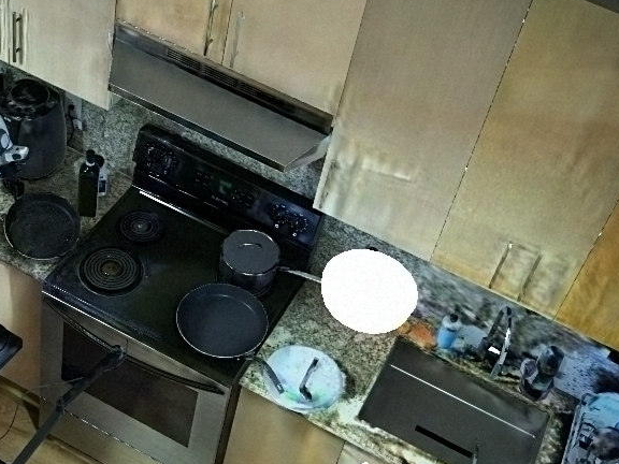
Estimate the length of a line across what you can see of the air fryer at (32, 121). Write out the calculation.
Real size: about 37.9 cm
Opposite edges: (17, 80), (52, 172)
Size in pixels = sqrt((52 - 17)^2 + (172 - 80)^2) = 98 px
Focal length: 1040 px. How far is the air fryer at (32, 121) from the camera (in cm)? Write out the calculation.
Depth = focal length * real size / size in pixels = 1040 * 37.9 / 98 = 402.2 cm
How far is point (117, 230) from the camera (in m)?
3.85
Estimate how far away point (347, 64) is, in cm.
297.0
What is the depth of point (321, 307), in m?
3.82
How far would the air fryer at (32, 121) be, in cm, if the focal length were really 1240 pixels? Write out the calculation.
Depth = focal length * real size / size in pixels = 1240 * 37.9 / 98 = 479.6 cm
